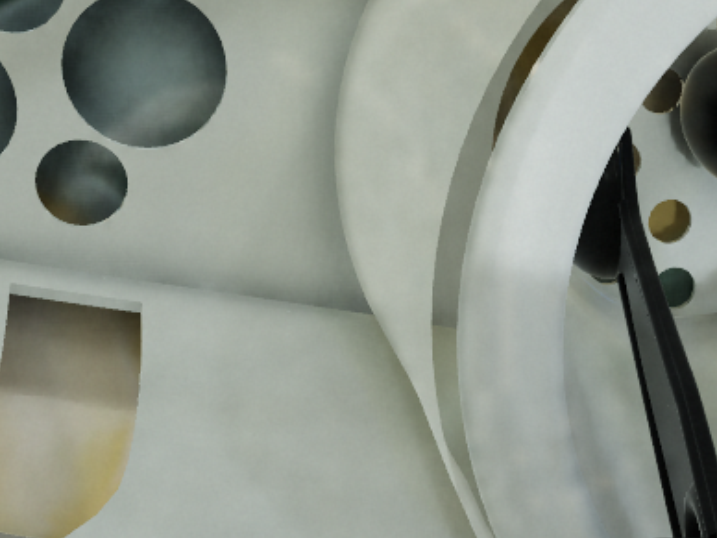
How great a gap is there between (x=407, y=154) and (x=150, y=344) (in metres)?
0.06

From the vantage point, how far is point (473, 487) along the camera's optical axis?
0.712ft

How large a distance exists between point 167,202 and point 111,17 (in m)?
0.03

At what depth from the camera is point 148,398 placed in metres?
0.22

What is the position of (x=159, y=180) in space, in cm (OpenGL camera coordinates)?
(-3.2, 1.4, -25.6)

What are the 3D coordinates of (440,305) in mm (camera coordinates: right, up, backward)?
(14, -6, -267)

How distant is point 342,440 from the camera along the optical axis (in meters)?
0.22

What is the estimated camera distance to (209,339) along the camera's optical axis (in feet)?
0.80

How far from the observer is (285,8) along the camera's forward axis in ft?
0.82

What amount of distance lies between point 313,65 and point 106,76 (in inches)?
1.38

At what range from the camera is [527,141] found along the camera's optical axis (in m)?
0.16

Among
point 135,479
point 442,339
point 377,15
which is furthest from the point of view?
point 442,339

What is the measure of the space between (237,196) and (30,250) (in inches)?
1.36

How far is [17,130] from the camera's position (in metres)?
0.25

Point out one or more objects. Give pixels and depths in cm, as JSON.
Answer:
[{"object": "medium black measuring spoon", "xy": [614, 195], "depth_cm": 23.3}]

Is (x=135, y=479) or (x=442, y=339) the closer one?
(x=135, y=479)

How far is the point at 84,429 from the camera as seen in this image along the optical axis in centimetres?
27.6

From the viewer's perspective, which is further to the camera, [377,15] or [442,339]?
[442,339]
